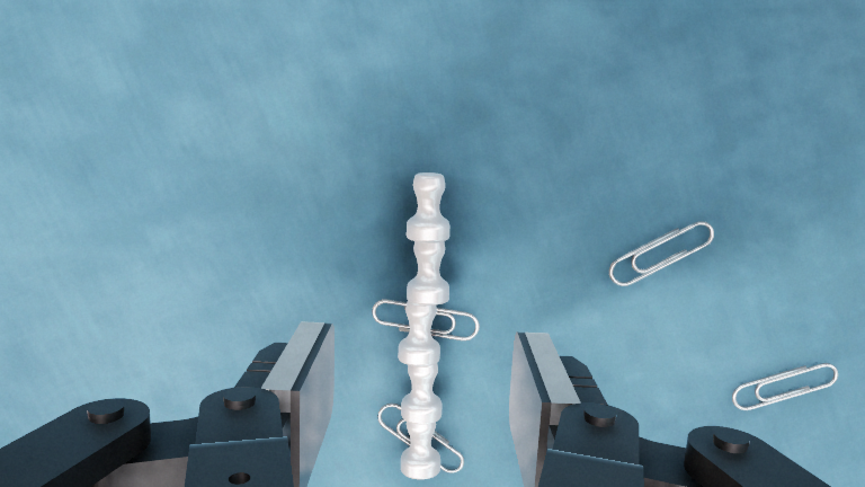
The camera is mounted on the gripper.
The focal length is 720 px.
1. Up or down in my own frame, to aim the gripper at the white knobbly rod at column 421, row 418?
Down.
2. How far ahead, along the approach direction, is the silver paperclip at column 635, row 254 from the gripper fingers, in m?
0.037 m.
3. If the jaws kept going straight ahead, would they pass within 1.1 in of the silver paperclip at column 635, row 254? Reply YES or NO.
NO.
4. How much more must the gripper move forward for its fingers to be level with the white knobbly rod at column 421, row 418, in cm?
2.5 cm.
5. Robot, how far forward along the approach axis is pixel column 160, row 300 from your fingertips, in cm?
3.8 cm.
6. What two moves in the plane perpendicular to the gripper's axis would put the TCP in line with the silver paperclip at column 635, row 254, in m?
0.054 m to the right / 0.018 m up.
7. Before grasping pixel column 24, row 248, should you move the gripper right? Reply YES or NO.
NO.
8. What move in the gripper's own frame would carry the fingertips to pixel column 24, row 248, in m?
0.104 m to the left / 0.019 m up / 0.038 m forward.
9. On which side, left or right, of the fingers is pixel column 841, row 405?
Right.
